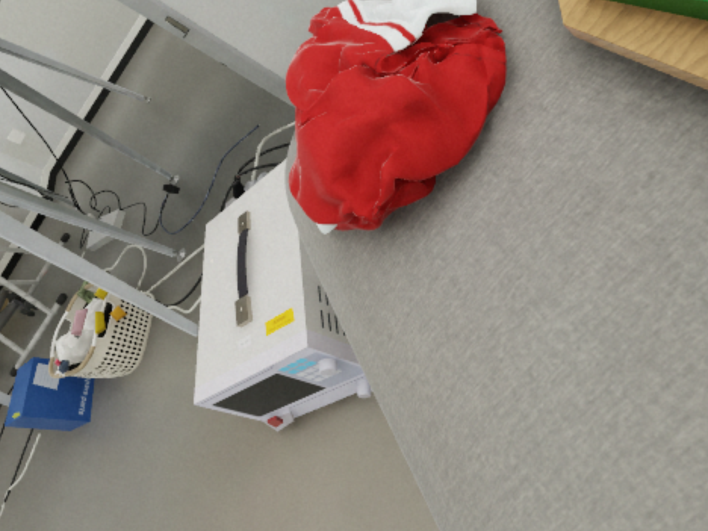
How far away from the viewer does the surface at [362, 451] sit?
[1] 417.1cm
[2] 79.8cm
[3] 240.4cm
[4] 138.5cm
2
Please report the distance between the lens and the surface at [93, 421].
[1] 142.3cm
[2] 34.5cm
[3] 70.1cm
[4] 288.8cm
1
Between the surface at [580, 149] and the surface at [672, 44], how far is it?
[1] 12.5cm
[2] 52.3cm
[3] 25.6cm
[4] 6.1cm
4
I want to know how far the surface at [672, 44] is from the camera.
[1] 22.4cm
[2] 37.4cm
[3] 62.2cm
1
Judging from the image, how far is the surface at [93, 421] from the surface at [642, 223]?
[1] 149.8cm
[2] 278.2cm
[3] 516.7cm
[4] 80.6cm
1
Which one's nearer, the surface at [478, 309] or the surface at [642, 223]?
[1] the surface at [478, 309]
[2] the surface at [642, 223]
2
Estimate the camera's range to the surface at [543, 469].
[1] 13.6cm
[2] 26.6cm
2
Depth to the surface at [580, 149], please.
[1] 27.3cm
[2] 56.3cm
1
